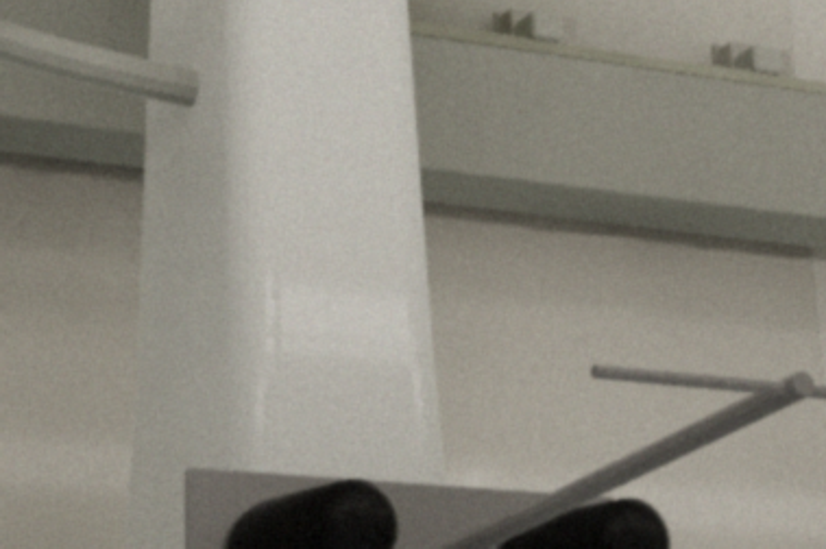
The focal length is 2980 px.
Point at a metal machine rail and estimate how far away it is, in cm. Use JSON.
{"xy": [759, 171], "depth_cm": 231.8}
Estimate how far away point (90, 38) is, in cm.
208.1
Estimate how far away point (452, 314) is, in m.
2.227
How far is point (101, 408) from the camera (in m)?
2.065
